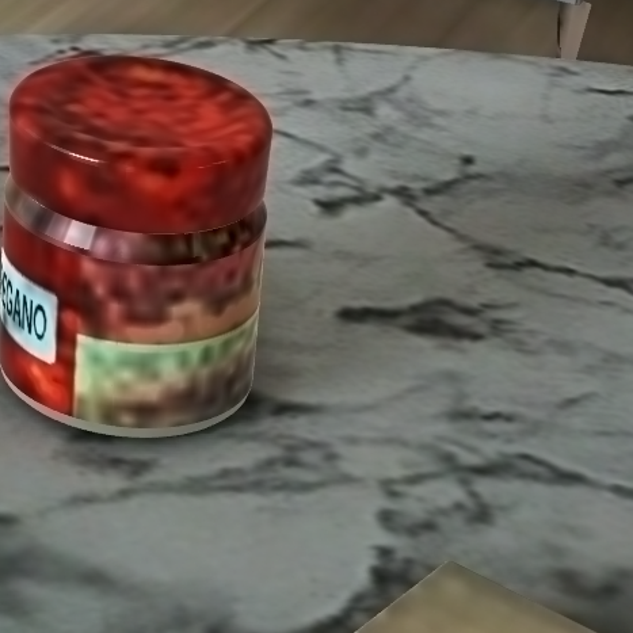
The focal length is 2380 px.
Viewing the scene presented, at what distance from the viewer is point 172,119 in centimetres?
39.4

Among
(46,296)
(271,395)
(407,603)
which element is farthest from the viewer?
(271,395)

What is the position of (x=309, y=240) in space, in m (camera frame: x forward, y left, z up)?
(0.475, 0.001, 0.015)

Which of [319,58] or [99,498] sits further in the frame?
[319,58]

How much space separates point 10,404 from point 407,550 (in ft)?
0.248

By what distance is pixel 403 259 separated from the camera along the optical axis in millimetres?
472

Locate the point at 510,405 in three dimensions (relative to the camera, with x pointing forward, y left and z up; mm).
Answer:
(428, -35, -16)

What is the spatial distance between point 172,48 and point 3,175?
80 millimetres

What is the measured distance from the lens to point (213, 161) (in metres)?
0.381

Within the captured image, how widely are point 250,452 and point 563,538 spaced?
0.181ft

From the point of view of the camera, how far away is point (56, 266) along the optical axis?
1.279 feet

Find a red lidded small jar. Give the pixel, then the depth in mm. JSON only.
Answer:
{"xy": [164, 330], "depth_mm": 393}

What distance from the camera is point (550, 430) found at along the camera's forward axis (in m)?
0.422

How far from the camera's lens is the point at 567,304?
0.463m

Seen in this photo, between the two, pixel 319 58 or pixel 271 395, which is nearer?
pixel 271 395

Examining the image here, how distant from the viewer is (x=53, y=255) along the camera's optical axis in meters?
0.389

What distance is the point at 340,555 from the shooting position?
1.253ft

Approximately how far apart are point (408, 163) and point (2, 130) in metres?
0.087
